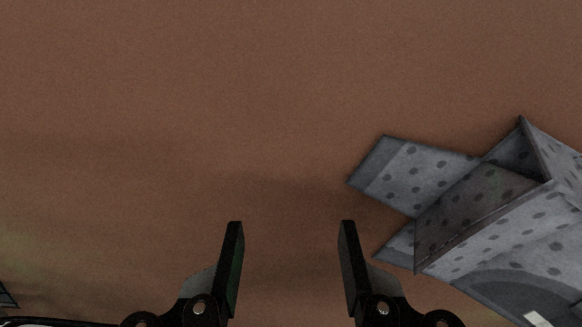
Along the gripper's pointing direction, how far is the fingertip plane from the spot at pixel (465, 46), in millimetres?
117 mm
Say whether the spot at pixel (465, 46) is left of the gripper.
nope
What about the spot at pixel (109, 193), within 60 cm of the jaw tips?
yep
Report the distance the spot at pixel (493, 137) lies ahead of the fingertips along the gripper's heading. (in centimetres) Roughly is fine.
12 cm
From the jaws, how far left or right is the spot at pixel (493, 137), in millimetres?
183 mm to the right
